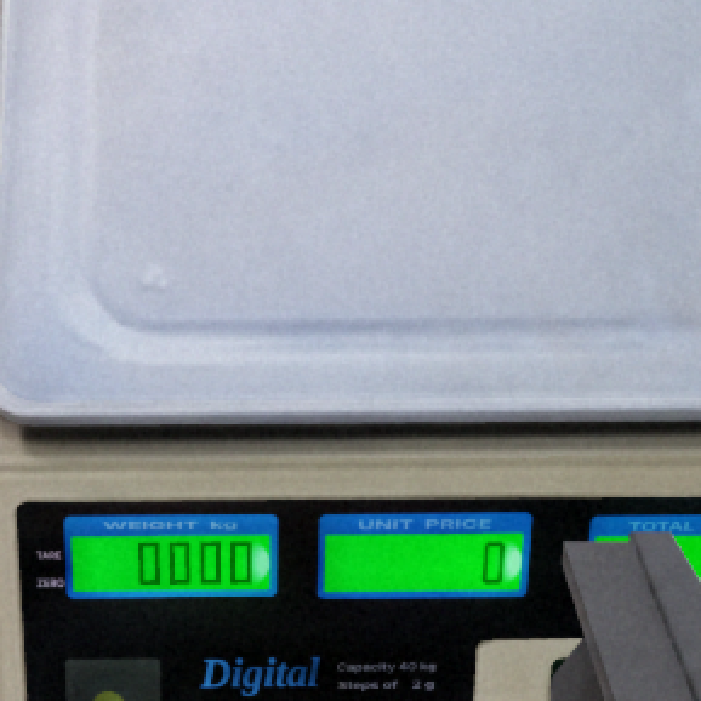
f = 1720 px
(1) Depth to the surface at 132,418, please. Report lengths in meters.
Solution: Its depth is about 0.474 meters.
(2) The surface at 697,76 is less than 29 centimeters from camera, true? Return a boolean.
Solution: false
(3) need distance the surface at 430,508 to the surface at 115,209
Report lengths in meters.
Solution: Best guess: 0.126 meters.
